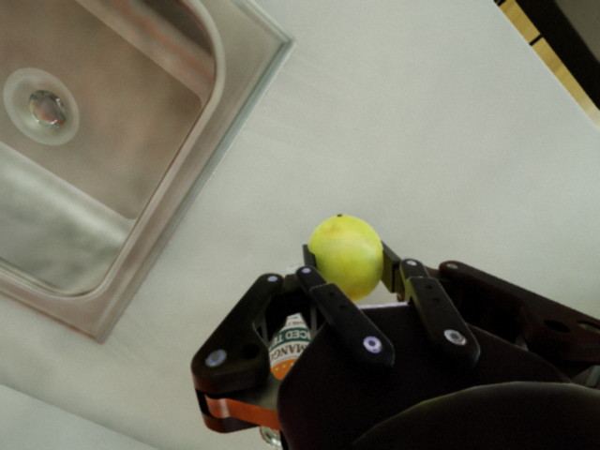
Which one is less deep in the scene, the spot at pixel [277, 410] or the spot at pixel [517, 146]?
The spot at pixel [277, 410].

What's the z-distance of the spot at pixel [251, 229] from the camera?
21.6 cm.

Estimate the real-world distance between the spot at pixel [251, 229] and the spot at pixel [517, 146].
I'd say 25.4 cm.

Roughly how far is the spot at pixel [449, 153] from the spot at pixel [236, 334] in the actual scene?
I'd say 22.4 cm.

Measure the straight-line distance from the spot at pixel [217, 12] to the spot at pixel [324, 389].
I'd say 23.9 cm.

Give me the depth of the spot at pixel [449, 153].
It's roughly 20.0 cm from the lens.

